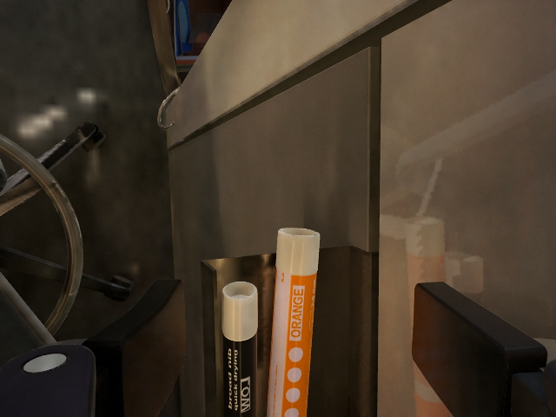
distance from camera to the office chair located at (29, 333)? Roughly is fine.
around 0.26 meters
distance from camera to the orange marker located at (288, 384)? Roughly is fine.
around 0.15 meters
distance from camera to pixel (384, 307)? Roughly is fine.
around 0.16 meters
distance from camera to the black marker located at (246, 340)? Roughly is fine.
around 0.14 meters
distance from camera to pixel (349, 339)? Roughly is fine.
around 0.18 meters
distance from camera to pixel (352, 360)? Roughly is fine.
around 0.18 meters
